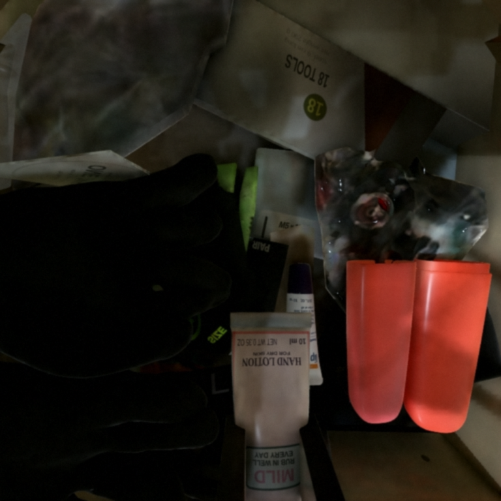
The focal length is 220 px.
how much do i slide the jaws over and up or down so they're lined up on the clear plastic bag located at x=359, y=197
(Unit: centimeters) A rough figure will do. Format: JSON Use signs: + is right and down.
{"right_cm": 7, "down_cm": -10}
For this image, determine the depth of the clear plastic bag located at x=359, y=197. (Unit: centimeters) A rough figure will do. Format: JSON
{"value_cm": 16}
